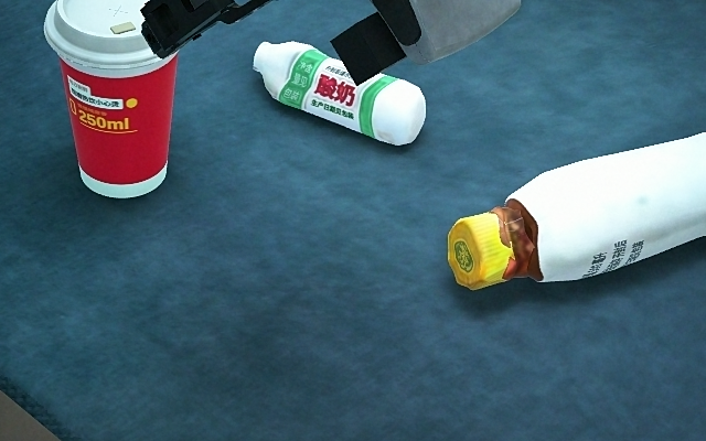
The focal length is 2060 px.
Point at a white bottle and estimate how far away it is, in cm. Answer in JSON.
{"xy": [653, 208], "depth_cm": 121.6}
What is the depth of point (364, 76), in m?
0.970
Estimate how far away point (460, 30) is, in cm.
95.6
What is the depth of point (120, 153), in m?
1.251
